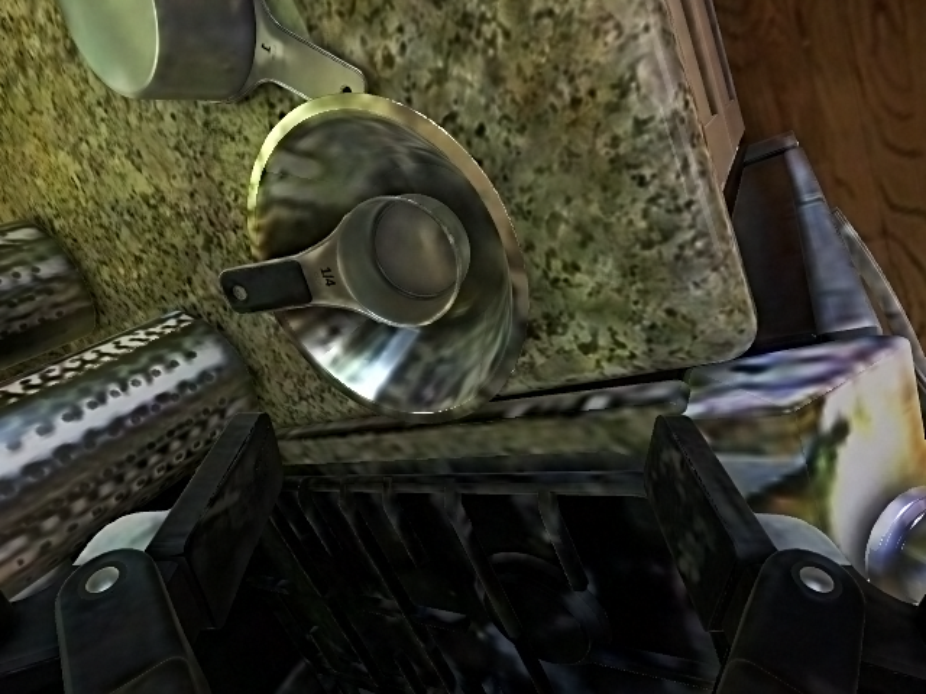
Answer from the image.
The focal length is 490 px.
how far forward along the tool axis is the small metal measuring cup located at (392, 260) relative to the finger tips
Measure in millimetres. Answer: approx. 133mm
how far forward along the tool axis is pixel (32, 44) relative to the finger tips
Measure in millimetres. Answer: approx. 282mm
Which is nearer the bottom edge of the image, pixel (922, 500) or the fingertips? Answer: pixel (922, 500)
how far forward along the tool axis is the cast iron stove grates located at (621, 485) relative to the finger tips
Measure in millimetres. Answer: approx. 64mm
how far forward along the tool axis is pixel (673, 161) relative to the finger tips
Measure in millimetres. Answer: approx. 89mm
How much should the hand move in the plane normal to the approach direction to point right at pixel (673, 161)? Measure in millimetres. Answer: right by 78mm, up by 48mm
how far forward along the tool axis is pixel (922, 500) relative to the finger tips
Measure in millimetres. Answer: approx. 35mm
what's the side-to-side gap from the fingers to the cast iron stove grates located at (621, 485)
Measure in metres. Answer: right by 0.072m
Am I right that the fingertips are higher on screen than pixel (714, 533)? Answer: yes
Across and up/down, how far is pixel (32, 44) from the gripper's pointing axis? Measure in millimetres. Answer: left by 286mm, up by 95mm
